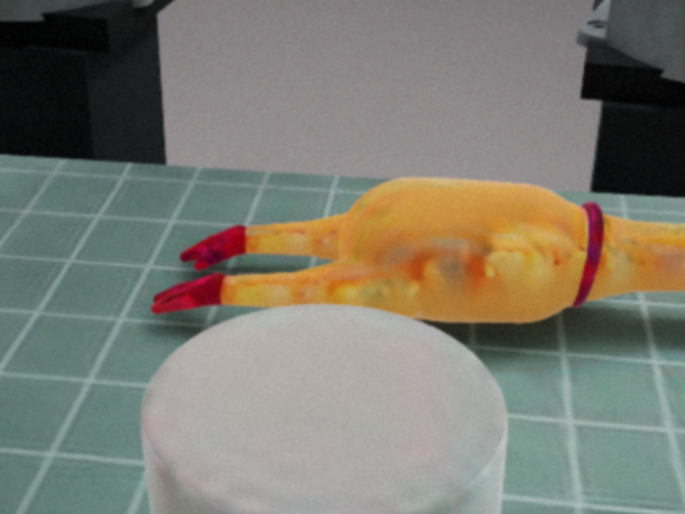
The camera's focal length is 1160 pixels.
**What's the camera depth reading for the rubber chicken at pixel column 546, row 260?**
0.485 m.

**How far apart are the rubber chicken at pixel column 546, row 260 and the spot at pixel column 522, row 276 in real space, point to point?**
0.012 m.

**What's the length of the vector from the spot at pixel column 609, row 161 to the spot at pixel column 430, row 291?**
0.325 m.

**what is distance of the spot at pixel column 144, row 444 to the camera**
0.181 m.

